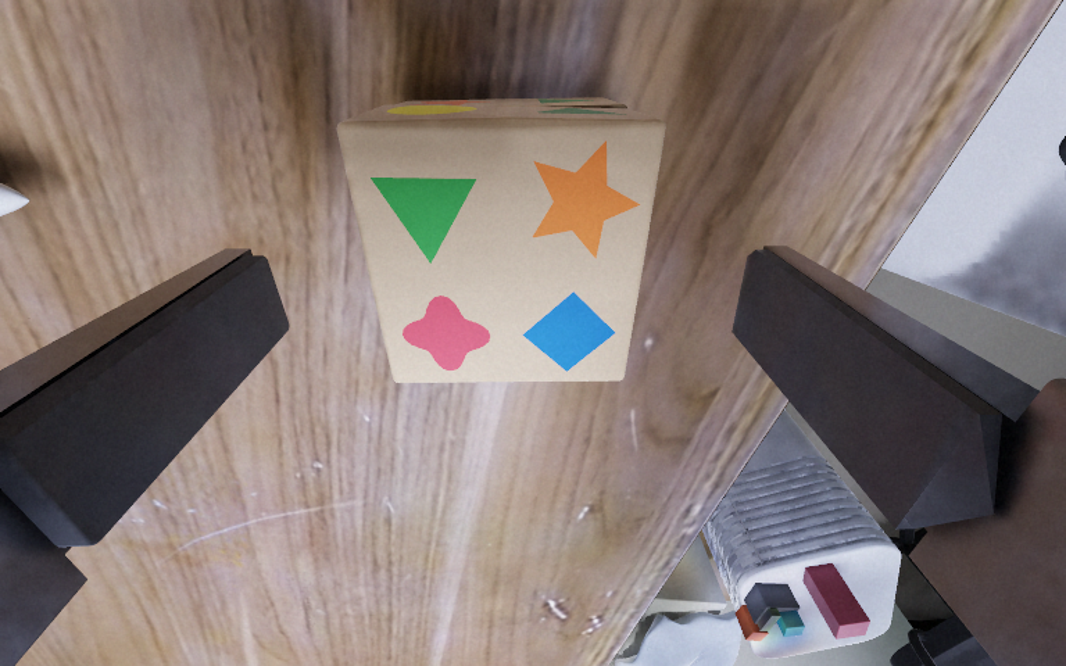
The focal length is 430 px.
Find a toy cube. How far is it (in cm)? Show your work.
Location: (505, 287)
Endpoints: (361, 241), (646, 238)
Size in pixels = √((646 - 361)² + (241 - 238)²) = 285 px
True size ≈ 4.9 cm
Depth = focal length × true size / size in pixels = 430 × 4.9 / 285 = 7.4 cm
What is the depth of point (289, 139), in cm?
10.9
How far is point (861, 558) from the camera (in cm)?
70.9
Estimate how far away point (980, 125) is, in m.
0.294
